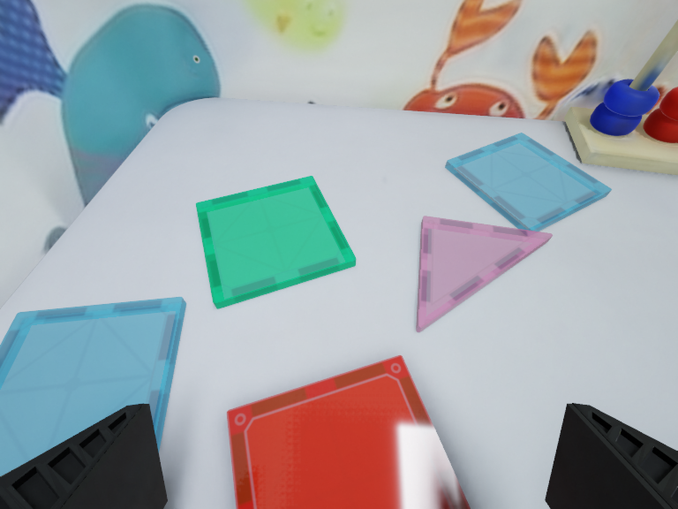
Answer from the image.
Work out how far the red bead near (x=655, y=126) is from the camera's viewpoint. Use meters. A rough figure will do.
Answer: 0.23 m
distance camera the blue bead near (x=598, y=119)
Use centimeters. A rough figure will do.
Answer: 24 cm
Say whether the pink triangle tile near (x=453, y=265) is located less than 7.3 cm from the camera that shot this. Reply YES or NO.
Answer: NO
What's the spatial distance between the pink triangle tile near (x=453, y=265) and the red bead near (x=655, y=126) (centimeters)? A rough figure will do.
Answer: 20 cm
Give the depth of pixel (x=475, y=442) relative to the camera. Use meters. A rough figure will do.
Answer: 0.13 m
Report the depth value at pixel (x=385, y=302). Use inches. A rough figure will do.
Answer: 6 in
